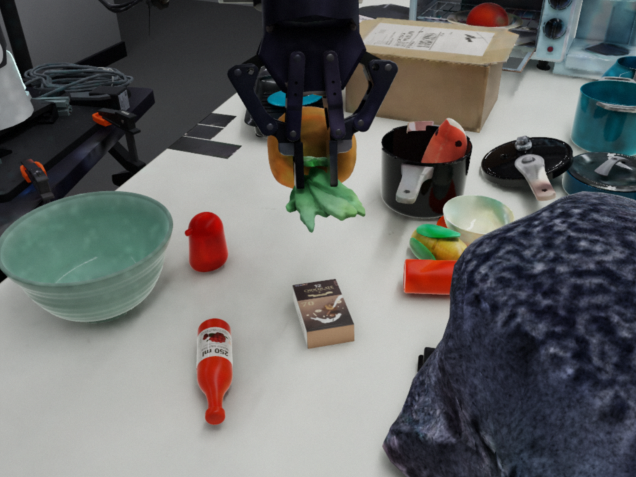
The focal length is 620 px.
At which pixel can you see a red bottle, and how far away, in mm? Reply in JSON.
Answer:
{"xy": [214, 356], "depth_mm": 541}

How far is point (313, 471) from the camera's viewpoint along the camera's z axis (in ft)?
1.576

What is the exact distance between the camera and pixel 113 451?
49.8cm

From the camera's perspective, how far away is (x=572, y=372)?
1.261 ft

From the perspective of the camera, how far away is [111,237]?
686mm

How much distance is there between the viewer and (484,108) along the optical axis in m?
0.985

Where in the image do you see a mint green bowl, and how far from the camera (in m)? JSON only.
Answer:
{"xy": [72, 241], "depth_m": 0.673}

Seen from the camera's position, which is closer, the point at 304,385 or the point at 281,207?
the point at 304,385

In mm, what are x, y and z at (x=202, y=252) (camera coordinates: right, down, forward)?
(-127, 15, 680)

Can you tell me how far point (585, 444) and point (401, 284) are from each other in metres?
0.323

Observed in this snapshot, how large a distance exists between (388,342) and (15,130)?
0.732 m

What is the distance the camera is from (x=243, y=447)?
0.500 metres

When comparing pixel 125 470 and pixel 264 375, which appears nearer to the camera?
pixel 125 470

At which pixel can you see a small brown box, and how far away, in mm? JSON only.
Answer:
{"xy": [332, 313], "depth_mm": 604}

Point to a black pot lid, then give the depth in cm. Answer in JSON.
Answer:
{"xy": [534, 167], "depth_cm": 81.1}

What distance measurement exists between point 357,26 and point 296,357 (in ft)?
0.989

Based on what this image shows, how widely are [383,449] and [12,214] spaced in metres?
0.578

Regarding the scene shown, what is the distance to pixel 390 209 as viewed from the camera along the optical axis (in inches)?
31.60

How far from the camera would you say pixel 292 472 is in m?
0.479

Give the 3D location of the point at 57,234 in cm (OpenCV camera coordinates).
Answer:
(-28.0, -0.5, 66.2)

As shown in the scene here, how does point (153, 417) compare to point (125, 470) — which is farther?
point (153, 417)
